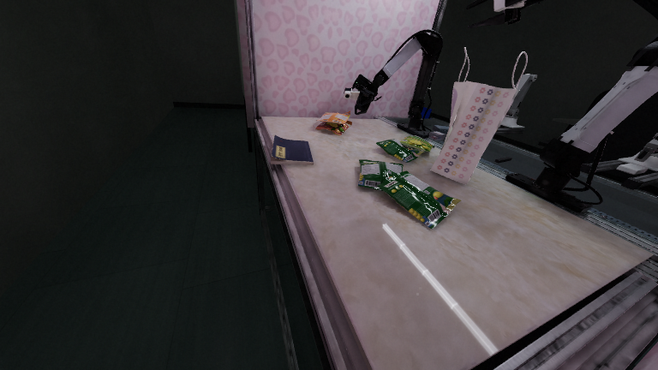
Tell which is farther away: the yellow green snack bag @ (416, 143) or the dark blue thin book @ (280, 150).

The yellow green snack bag.

Which lies at the greater depth: pixel (2, 247) or the white paper bag @ (471, 116)?

Pixel (2, 247).

Need depth of pixel (113, 257) from the camera. Report lengths in mm.

1130 millimeters.

please estimate depth for pixel (296, 80)
Report lengths in mm.

1085 millimeters.

Measure the straight-line distance from the dark blue thin book @ (280, 150) to the yellow green snack bag @ (416, 143). Report lengths in mm.

557 millimeters.

If I drew a straight line from pixel (643, 283) to the white paper bag @ (471, 116), how long would it be? Report lengths in mm.

487 millimeters.

Can you estimate how far pixel (2, 247) is from pixel (598, 225)? Report lengths in mm.

2206 millimeters.

